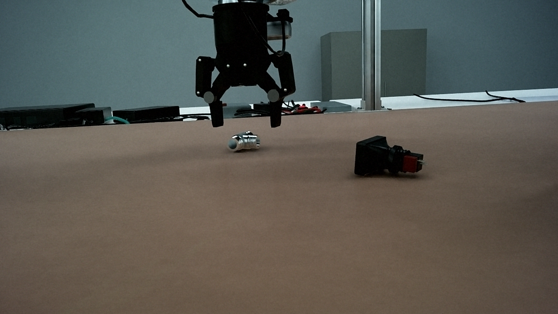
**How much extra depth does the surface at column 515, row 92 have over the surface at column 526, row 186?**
Depth difference is 50.5 inches.

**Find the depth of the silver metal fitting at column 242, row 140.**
I'd estimate 23.3 inches.

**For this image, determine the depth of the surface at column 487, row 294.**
I'd say 7.7 inches.

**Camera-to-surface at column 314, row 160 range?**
Close to 20.1 inches.

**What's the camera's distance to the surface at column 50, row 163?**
22.6 inches from the camera.

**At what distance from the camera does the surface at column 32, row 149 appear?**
Looks like 27.9 inches.

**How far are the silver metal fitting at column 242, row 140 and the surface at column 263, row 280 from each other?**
~15.3 inches

